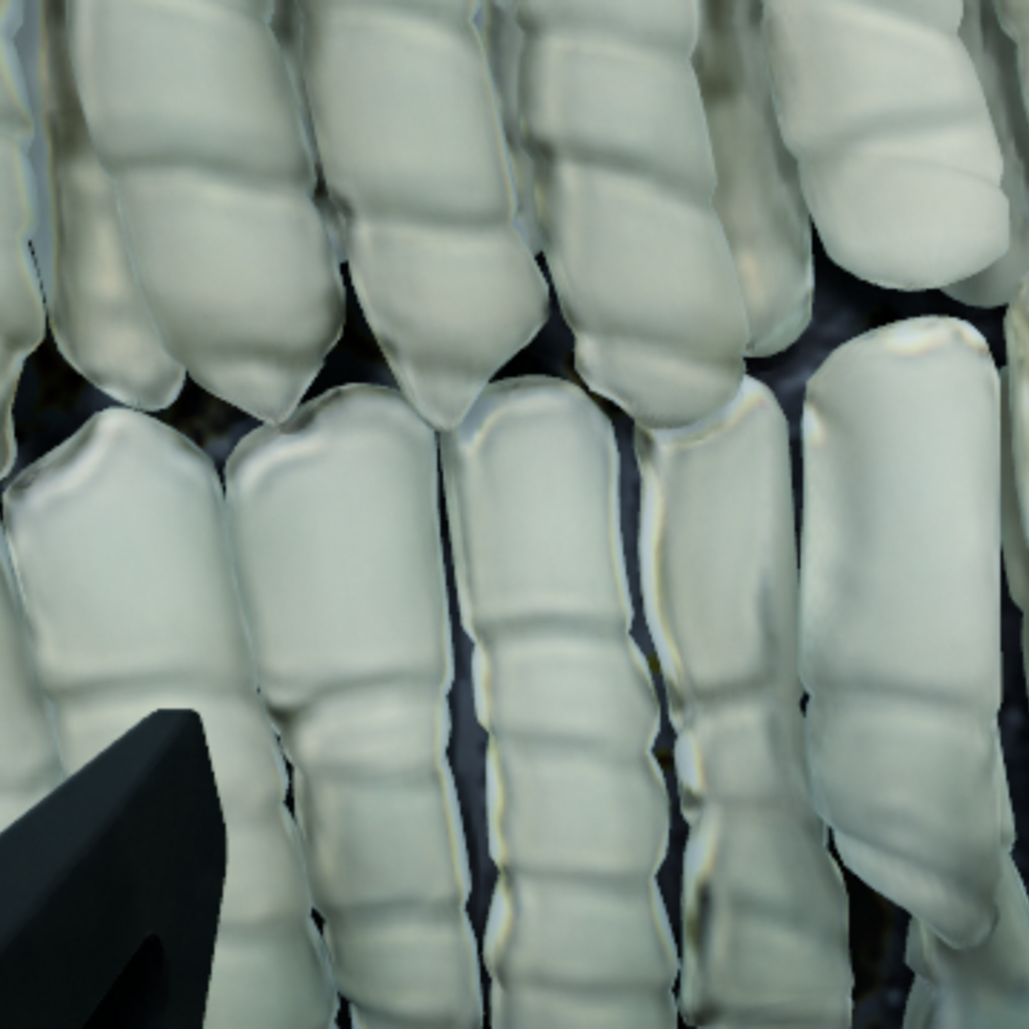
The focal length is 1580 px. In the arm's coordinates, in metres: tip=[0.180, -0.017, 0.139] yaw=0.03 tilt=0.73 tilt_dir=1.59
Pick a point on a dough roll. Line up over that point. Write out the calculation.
Dough roll: pixel (910, 564)
Where the gripper would land: (630, 733)
Error right in the image ≈ 0.030 m
Error up in the image ≈ 0.018 m
Image right, in the arm's axes = (cos(yaw), sin(yaw)) = (cos(0.03), sin(0.03)) = (1.000, 0.030)
Image up, in the arm's axes = (-sin(yaw), cos(yaw)) = (-0.030, 1.000)
Move = error right × image right + error up × image up = 0.030 × (1.000, 0.030) + 0.018 × (-0.030, 1.000) = (0.029, 0.019) m
New position = tip + move = (0.180, -0.017) + (0.029, 0.019) = (0.209, 0.002) m
Length of the move = √(0.029² + 0.019²) = 0.035 m
Already lined up (within 0.02 m)? 0.035 ≥ 0.02, so no
